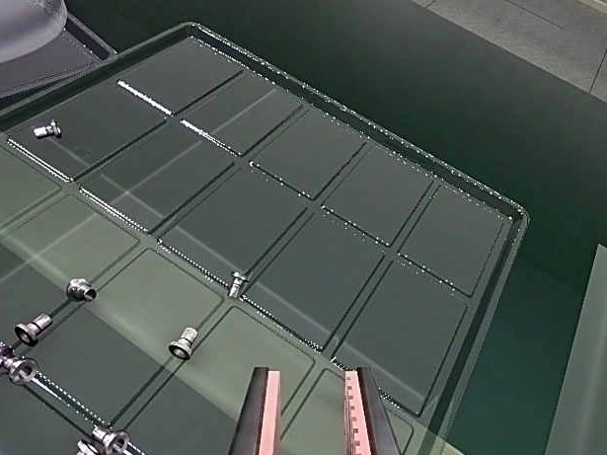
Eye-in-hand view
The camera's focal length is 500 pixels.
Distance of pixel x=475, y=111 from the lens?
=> 36.0 centimeters
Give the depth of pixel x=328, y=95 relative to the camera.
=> 33.0 centimeters
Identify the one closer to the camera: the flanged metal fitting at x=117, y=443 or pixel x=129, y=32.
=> the flanged metal fitting at x=117, y=443
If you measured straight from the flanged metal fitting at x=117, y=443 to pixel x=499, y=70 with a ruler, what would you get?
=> 38.4 centimeters
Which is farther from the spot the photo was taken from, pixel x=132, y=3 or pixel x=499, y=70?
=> pixel x=499, y=70
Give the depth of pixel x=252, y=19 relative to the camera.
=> 36.9 centimeters
